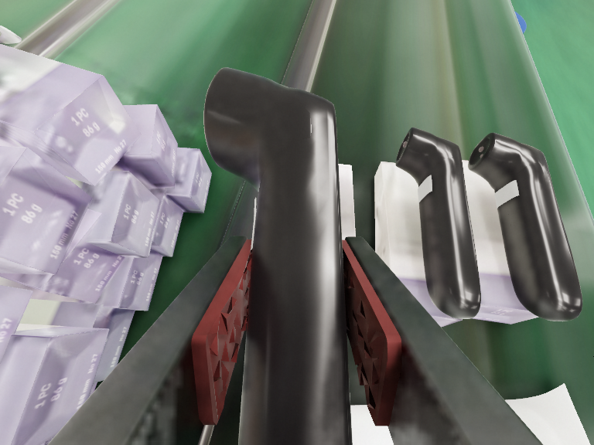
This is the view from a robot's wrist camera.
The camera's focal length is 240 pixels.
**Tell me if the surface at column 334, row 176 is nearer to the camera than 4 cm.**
no

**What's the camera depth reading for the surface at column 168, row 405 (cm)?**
2.7

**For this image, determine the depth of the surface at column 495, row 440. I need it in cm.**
2.1

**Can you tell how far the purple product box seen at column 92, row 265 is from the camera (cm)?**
15.3

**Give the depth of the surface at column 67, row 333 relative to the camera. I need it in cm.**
12.9

